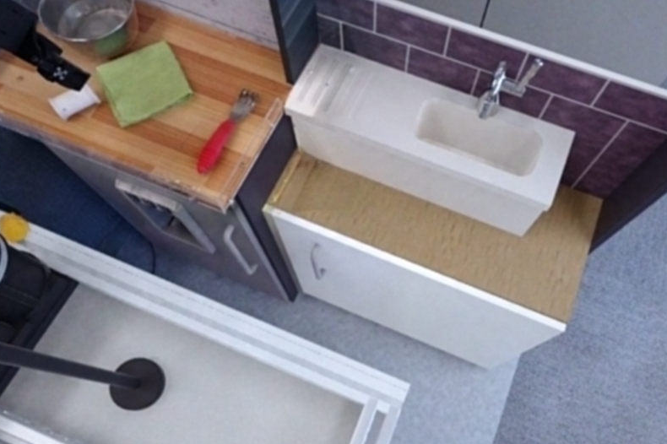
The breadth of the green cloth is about 105mm.
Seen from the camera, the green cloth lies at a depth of 634mm.
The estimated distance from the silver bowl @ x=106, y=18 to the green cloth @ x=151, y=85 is 149mm.
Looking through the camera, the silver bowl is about 678mm away.
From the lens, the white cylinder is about 599mm away.
